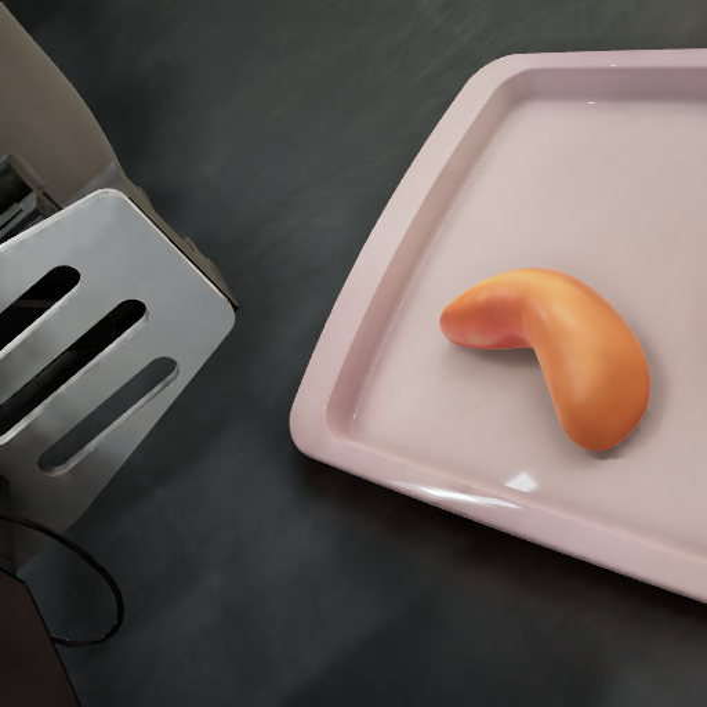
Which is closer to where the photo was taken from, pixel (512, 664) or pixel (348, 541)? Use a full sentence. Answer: Between pixel (512, 664) and pixel (348, 541), the one more in the foreground is pixel (512, 664).
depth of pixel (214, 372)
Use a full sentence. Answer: Pixel (214, 372) appears at a camera distance of 13.4 in.
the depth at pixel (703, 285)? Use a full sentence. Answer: The camera depth at pixel (703, 285) is 10.3 in.
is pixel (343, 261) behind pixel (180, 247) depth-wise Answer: Yep
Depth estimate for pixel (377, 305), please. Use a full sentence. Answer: In camera coordinates, pixel (377, 305) has a depth of 12.1 in.
